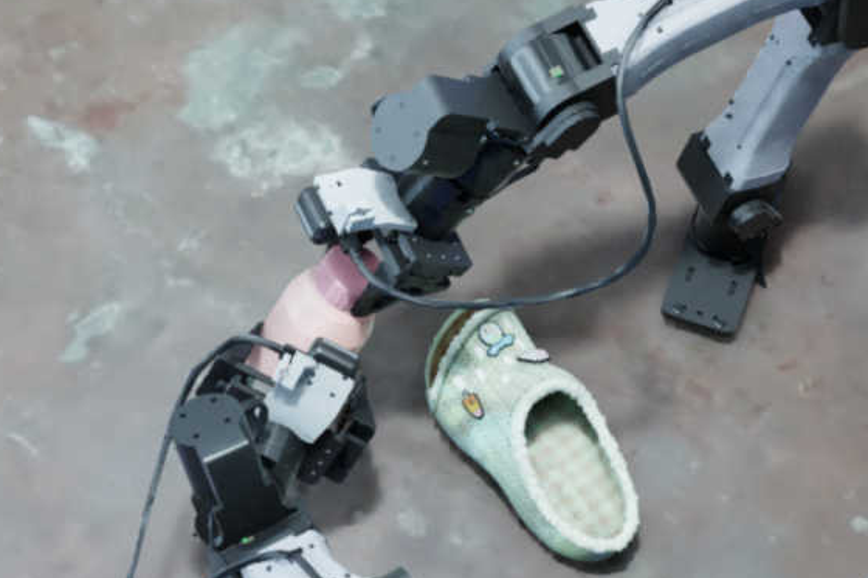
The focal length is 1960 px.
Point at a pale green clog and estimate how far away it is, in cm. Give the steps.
Position in the image: (521, 448)
Edges: (442, 325), (630, 542)
Span in the image = √((630 − 442)² + (542 − 325)²) = 287 px
Physical span ≈ 26.0 cm
Distance from the camera = focal length × physical span / span in the image = 1960 × 26.0 / 287 = 177.6 cm
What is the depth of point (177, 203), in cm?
185.0
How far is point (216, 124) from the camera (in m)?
1.888
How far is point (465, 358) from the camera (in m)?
1.698
